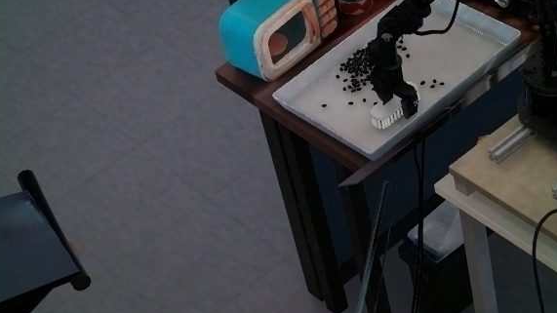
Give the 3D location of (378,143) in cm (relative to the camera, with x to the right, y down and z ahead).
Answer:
(17.0, -2.2, 251.3)

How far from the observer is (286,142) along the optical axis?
291.4 cm

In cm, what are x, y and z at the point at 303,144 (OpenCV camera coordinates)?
(5.0, -2.3, 291.5)

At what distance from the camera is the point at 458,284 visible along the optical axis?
3134mm

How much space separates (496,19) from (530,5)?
6.7cm

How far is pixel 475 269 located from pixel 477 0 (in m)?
0.507

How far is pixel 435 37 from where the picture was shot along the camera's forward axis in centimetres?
268.6

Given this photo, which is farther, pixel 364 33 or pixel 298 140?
pixel 298 140

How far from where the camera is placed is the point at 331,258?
3138 millimetres

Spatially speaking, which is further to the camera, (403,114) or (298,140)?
(298,140)

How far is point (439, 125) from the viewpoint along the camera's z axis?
100.34 inches

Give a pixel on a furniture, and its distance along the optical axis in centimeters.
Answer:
[25, 181], 279.7 centimeters

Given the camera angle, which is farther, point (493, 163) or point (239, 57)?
point (239, 57)

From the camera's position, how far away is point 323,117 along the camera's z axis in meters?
2.588

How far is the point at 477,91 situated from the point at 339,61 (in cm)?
26.3

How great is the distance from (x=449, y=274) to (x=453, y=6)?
64.9 centimetres

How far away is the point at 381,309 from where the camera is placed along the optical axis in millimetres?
3052

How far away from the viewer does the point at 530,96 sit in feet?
7.998
